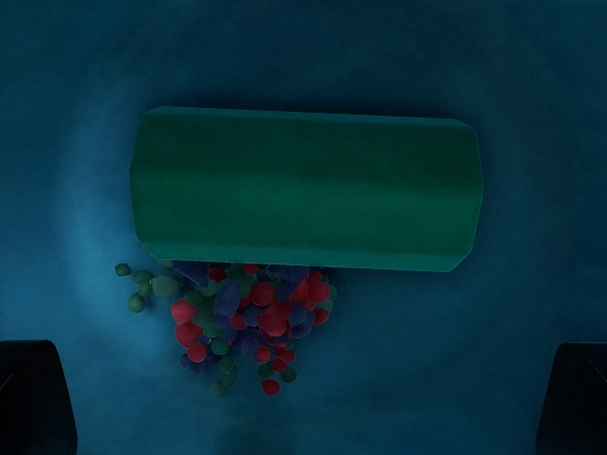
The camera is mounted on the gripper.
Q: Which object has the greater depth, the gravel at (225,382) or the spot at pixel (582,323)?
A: The gravel at (225,382), I'd say.
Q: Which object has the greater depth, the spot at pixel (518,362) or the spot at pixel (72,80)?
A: The spot at pixel (518,362), I'd say.
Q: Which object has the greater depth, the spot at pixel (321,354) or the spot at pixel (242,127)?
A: The spot at pixel (321,354), I'd say.
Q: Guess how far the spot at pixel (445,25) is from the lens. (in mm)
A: About 93 mm.
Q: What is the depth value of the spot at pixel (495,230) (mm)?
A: 109 mm or so.
